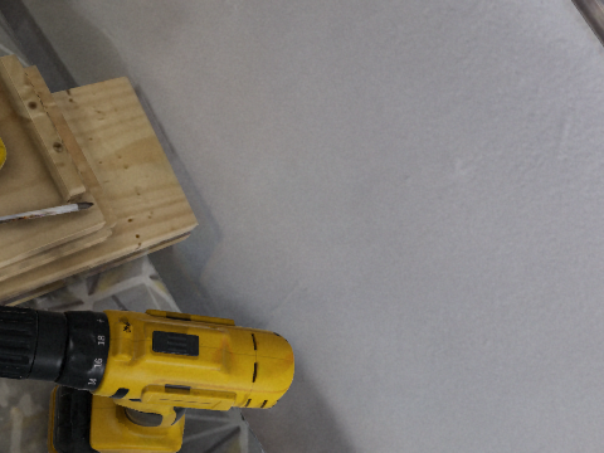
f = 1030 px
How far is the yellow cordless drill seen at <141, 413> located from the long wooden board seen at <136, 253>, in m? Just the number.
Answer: 0.180
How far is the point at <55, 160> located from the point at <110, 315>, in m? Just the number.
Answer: 0.181
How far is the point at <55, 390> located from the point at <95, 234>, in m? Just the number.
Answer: 0.119
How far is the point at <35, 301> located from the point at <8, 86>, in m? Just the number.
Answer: 0.160
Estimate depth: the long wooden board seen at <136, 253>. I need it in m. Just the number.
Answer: 0.810
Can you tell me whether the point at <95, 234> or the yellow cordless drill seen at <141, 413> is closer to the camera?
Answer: yellow cordless drill seen at <141, 413>
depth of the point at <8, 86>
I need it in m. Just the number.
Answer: 0.736
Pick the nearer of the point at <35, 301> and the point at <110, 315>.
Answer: point at <110, 315>
